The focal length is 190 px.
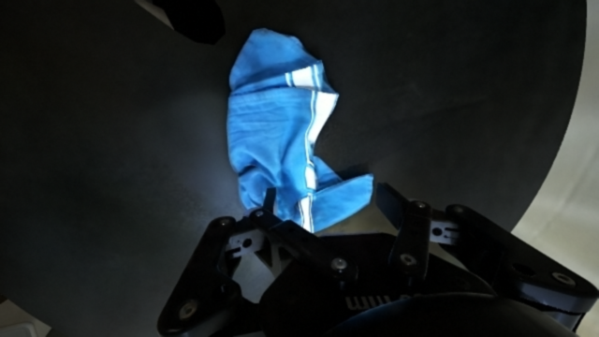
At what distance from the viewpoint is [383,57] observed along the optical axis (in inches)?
10.39

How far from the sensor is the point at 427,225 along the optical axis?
8.9 cm

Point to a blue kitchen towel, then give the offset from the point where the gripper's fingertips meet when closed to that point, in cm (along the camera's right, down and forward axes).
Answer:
[289,118], offset (-3.4, -8.3, 7.2)

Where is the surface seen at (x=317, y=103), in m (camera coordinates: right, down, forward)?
(0.023, -0.083, 0.243)

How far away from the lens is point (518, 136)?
0.373 m

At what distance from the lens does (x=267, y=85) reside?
22.2cm

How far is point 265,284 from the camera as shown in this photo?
402mm

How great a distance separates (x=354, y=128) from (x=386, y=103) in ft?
0.199

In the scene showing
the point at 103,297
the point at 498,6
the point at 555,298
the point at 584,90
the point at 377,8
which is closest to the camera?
the point at 555,298

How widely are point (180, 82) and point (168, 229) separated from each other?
0.746ft

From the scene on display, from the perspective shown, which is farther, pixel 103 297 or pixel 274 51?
pixel 103 297

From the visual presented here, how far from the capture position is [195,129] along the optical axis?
254mm

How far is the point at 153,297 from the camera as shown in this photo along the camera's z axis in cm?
35.7

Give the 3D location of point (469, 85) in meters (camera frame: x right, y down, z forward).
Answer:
(0.276, -0.134, 0.307)

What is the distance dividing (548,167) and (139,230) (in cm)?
83.2

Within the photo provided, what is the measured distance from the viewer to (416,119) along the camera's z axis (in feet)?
1.027

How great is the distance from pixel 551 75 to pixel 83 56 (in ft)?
2.247

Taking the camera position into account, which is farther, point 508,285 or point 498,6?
point 498,6
